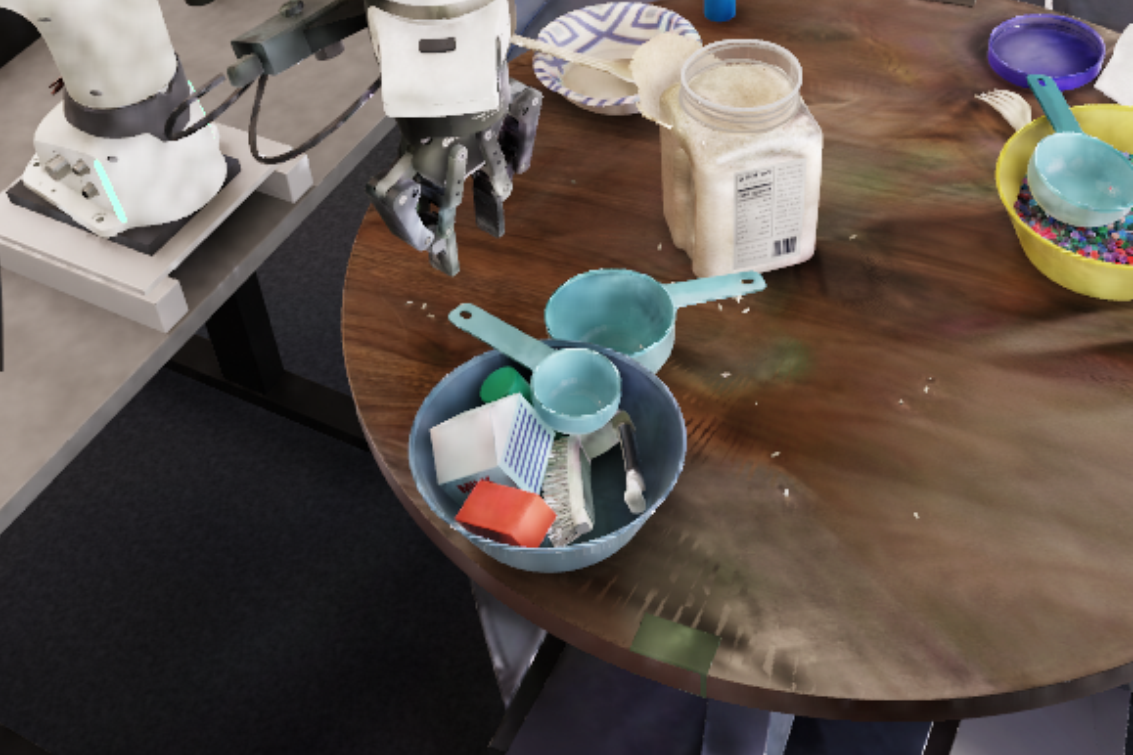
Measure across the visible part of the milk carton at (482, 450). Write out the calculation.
True size ≈ 8.1 cm
Opposite edges: (434, 458), (553, 439)
Size in the image = √((553 − 434)² + (458 − 439)²) = 121 px
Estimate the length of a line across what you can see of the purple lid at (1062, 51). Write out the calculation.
True size ≈ 10.0 cm
Opposite edges: (988, 51), (1105, 51)
Size in the image = 1105 − 988 = 117 px
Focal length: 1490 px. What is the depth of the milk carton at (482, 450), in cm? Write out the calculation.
Distance from the camera = focal length × true size ÷ size in the image = 1490 × 8.1 ÷ 121 = 99.7 cm
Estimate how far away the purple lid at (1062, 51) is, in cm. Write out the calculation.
Distance from the camera = focal length × true size ÷ size in the image = 1490 × 10.0 ÷ 117 = 127.4 cm
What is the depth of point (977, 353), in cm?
105.5
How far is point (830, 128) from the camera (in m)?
1.246
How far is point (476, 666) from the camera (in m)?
2.155
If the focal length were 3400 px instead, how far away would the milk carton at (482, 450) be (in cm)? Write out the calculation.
Distance from the camera = focal length × true size ÷ size in the image = 3400 × 8.1 ÷ 121 = 227.6 cm
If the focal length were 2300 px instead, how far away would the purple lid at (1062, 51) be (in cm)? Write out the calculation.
Distance from the camera = focal length × true size ÷ size in the image = 2300 × 10.0 ÷ 117 = 196.6 cm
